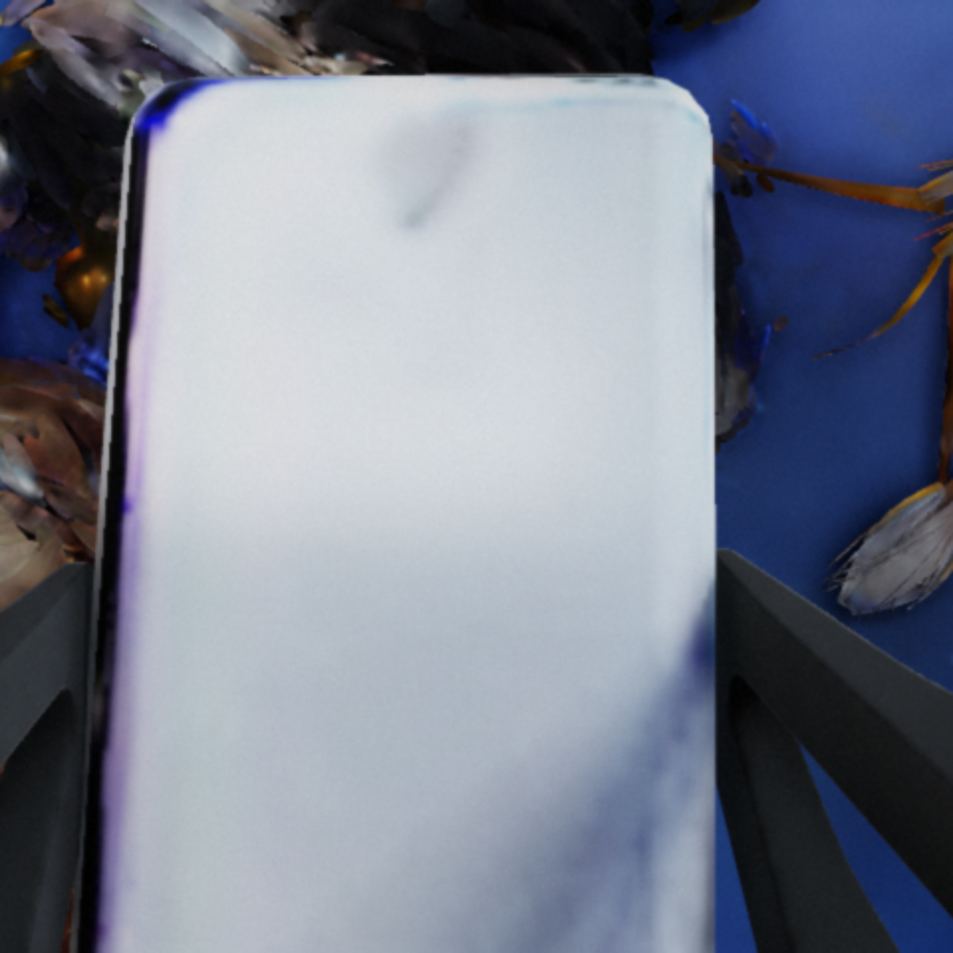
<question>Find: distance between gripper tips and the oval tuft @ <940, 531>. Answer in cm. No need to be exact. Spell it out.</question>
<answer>Twenty-three centimetres</answer>
